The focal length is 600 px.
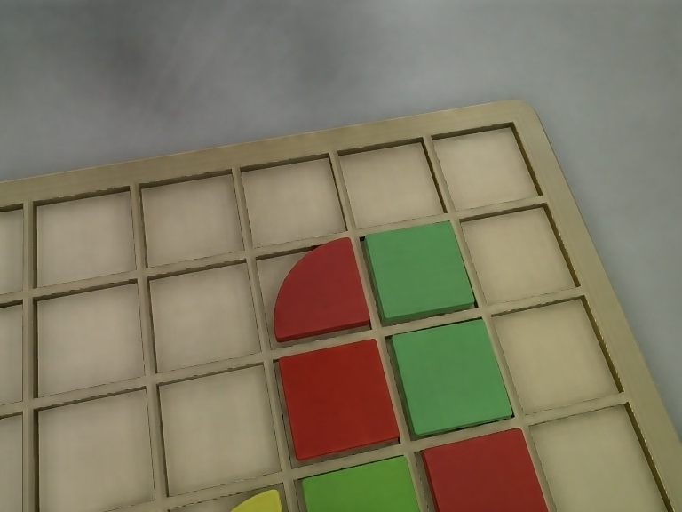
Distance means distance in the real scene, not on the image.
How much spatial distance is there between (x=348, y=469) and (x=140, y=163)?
0.337 feet

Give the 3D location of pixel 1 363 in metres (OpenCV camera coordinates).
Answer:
(-0.085, 0.027, 0.150)

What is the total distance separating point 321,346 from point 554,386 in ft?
0.20

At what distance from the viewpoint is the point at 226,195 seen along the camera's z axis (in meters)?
0.17

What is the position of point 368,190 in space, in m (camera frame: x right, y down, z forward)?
(0.008, -0.019, 0.175)

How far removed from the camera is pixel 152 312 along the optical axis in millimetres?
157

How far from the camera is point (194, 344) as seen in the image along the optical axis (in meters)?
0.15

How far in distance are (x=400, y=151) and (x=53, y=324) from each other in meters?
0.11

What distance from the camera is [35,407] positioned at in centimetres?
14.3

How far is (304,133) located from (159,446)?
0.10 metres

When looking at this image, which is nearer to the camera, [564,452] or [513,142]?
[564,452]

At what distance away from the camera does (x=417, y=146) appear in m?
0.18

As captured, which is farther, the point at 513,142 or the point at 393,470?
the point at 513,142

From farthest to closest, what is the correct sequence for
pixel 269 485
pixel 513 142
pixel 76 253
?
1. pixel 513 142
2. pixel 76 253
3. pixel 269 485

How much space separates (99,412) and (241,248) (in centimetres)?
5.5

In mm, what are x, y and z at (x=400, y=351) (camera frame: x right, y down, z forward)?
(15, 24, 150)

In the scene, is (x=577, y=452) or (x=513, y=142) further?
(x=513, y=142)

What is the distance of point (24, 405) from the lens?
14.3cm

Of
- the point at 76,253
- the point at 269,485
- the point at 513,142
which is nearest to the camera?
the point at 269,485

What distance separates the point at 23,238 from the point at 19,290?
14mm

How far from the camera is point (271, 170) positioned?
0.578 ft

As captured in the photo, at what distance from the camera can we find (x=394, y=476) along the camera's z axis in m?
0.14

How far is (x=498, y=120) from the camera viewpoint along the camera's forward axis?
0.18 meters
